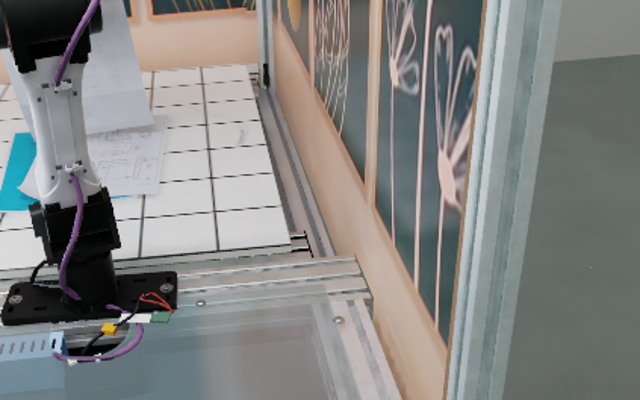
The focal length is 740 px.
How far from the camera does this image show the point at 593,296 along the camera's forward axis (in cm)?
211.3

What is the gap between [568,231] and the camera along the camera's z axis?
2399 millimetres

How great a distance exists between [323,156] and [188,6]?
57.9cm

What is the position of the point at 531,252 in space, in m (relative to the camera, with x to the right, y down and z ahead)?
(0.621, 0.154, 2.296)

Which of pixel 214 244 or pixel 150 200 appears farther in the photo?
pixel 150 200

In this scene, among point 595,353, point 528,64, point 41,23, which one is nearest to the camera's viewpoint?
point 528,64

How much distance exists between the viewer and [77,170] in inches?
28.58

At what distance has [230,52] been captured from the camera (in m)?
1.543

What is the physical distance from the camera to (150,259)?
3.018 feet

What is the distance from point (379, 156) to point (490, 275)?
0.289 metres

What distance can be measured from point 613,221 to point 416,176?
1.984 m

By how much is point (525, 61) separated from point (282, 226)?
0.584 m

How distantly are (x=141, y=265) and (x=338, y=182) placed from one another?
0.280m

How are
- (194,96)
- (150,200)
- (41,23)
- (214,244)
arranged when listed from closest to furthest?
(41,23) → (214,244) → (150,200) → (194,96)

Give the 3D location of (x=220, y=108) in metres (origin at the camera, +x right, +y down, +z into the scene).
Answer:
(-0.182, -0.167, 1.335)

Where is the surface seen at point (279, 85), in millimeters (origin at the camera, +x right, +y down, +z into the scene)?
(-85, -235, 1517)

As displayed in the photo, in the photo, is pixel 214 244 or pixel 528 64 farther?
pixel 214 244

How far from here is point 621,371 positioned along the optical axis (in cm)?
185.8

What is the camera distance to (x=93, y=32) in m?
0.622

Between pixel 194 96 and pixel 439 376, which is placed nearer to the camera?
pixel 439 376

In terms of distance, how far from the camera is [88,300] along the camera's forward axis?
80.3cm

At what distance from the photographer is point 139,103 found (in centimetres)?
118.7

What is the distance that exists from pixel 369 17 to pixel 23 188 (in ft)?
1.971
